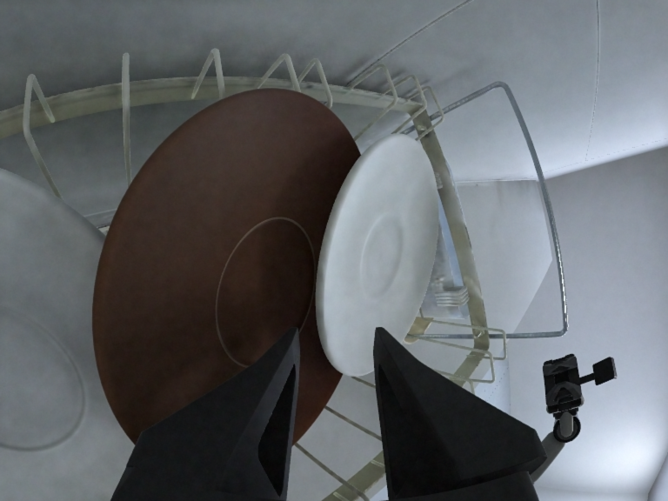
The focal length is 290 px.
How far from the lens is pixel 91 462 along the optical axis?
7.0 cm

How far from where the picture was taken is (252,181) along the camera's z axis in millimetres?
91

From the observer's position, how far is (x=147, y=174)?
47mm

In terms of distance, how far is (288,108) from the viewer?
8.5cm

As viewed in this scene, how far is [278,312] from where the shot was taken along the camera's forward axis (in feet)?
0.404

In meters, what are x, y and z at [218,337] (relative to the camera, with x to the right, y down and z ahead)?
(-0.039, 0.030, 0.089)

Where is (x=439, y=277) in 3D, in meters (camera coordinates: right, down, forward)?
(0.085, 0.022, 0.222)

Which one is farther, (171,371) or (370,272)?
(370,272)

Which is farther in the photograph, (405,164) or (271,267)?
(405,164)

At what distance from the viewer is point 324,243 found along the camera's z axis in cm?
10.4

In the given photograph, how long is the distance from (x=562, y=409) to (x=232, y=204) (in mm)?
582

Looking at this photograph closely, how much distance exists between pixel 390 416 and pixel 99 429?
11.9 cm

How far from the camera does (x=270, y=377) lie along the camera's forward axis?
67 millimetres

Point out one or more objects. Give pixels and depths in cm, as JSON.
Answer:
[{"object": "small white saucer", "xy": [397, 255], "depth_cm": 18.4}]

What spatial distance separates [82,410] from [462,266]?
24.7 centimetres

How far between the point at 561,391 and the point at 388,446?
48.1cm

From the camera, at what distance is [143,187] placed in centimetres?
4.7

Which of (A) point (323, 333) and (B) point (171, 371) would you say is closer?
(B) point (171, 371)
